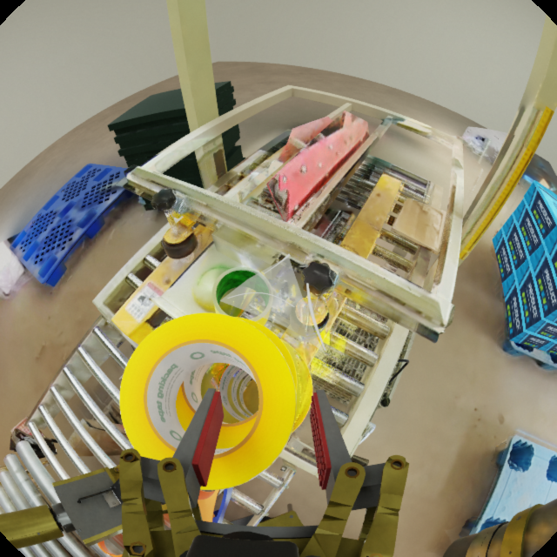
<question>distance camera the black knob seen at 318,284</question>
<answer>30.9 cm</answer>
<question>Looking at this photo, is the yellow tape roll seen at 177,338 or the thin roller seen at 88,359 farther from where the picture was taken?</question>
<answer>the thin roller</answer>
<question>What's the camera's distance to the surface at 297,458?</question>
<answer>39.7 cm</answer>
<question>The surface at 314,299 is how far from the camera?</question>
<answer>36.2 cm</answer>
<question>For this image, is the camera closer to the surface at 358,489 or not, when compared with the surface at 346,278? Return a boolean.</question>
<answer>true</answer>
